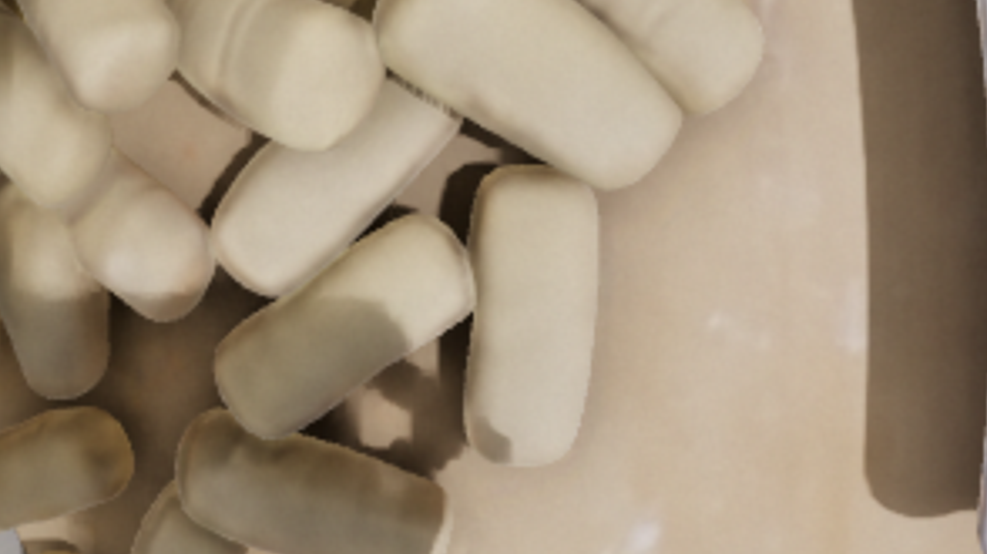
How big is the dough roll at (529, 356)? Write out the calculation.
Physical size ≈ 6.5 cm
Edges: (527, 466), (534, 165)
Size in the image = √((534 - 527)² + (466 - 165)²) = 301 px
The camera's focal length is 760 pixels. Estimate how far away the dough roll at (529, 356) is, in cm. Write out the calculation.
Distance = focal length · physical size / size in the image = 760 · 6.5 / 301 = 16.4 cm
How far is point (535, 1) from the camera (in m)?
0.121
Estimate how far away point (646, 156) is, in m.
0.145
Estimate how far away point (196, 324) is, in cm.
17.6
